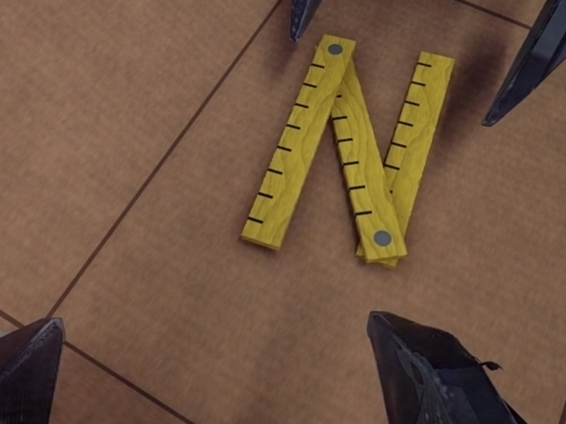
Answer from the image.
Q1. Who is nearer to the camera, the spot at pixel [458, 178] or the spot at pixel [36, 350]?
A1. The spot at pixel [36, 350], I think.

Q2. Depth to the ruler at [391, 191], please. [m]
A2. 0.241 metres or so.

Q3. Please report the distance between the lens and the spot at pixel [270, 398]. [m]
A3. I'd say 0.206 metres.

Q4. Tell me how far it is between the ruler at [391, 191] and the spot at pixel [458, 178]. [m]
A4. About 0.033 metres apart.

